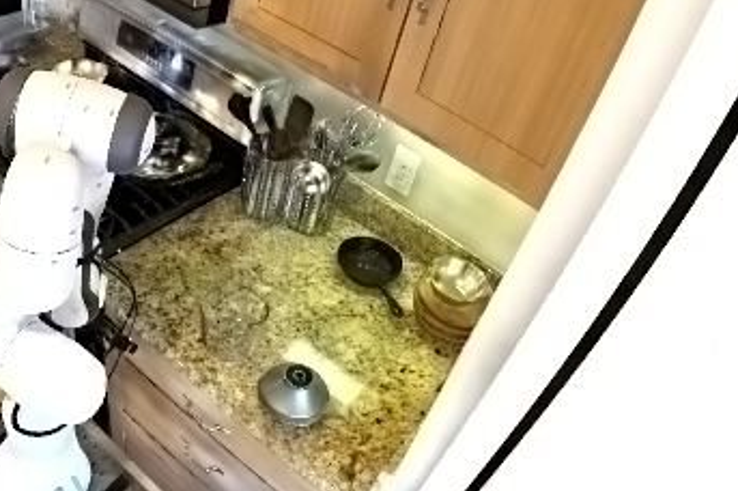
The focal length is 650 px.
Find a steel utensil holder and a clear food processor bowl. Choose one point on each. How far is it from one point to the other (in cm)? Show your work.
Steel utensil holder: pixel (263, 207), depth: about 154.0 cm
Clear food processor bowl: pixel (229, 313), depth: about 131.4 cm
Difference across the image: about 23.3 cm
Depth difference = 154.0 - 131.4 = 22.6 cm
Straight-line distance = sqrt(difference across the image^2 + depth difference^2) = sqrt(23.3^2 + 22.6^2) = 32.5 cm
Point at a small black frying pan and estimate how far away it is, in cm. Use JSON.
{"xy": [364, 263], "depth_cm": 155.2}
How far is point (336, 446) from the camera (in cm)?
116.9
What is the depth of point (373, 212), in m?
1.620
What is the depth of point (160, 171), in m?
1.452
